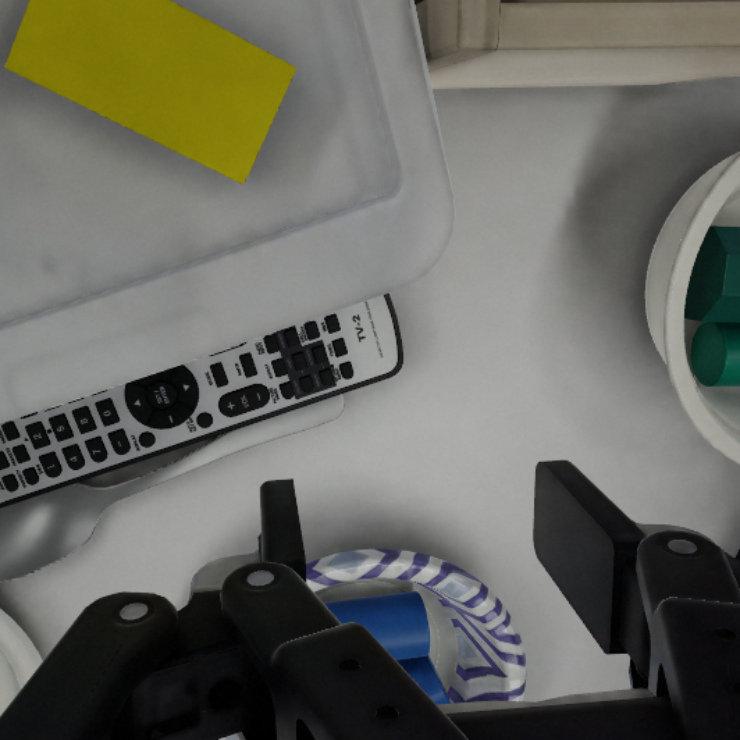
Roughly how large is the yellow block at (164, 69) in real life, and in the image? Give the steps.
Real span ≈ 5.9 cm
Edges: (29, 2), (271, 123)
Apparent span = √((271 − 29)² + (123 − 2)²) = 271 px
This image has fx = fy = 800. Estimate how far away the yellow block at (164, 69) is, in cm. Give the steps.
Distance = focal length × real span ÷ apparent span = 800 × 5.9 ÷ 271 = 17.4 cm
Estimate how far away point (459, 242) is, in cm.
34.5
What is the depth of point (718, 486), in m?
0.394
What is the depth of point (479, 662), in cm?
38.1
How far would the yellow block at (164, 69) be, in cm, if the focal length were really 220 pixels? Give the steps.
Distance = focal length × real span ÷ apparent span = 220 × 5.9 ÷ 271 = 4.8 cm
